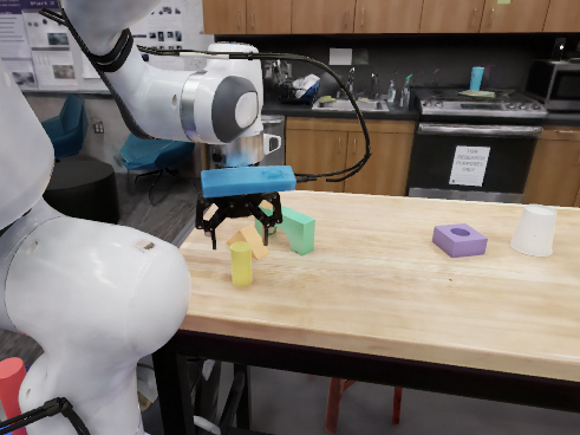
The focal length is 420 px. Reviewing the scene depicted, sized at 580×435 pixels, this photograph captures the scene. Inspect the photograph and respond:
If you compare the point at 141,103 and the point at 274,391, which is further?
the point at 274,391

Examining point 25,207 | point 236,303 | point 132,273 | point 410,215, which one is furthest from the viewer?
point 410,215

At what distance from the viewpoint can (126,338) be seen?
1.006 feet

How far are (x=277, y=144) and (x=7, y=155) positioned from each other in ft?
1.644

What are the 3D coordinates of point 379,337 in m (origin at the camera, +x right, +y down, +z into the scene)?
(0.139, 0.187, 0.667)

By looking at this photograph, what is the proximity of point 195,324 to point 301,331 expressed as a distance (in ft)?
0.599

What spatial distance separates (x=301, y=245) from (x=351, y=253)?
0.110 m

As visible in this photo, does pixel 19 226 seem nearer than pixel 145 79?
Yes

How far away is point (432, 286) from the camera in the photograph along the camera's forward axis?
795 millimetres

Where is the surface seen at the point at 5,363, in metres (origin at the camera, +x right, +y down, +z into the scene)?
(-0.376, 0.193, 0.528)

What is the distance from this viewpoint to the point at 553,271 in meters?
0.855

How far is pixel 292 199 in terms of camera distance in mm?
1161

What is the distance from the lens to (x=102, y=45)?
433 millimetres

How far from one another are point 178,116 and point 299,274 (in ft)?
1.351

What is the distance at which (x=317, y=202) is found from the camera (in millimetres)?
1141

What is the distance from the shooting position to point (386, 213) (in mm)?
1087

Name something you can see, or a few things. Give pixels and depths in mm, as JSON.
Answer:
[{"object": "yellow cylinder", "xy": [239, 279], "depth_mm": 768}, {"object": "purple block", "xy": [451, 240], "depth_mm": 883}]

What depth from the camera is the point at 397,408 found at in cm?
164.8
